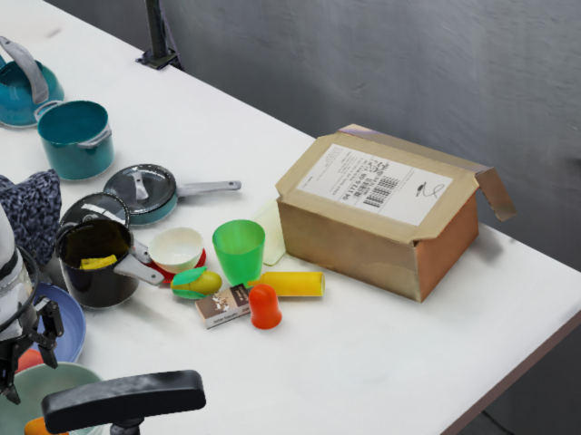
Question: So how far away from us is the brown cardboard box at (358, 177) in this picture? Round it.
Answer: Somewhere near 285cm.

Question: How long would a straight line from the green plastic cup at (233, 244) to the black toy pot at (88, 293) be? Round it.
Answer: 22cm or so.

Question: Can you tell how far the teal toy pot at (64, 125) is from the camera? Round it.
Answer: Roughly 315cm.

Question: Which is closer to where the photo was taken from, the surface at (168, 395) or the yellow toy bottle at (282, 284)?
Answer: That's the surface at (168, 395).

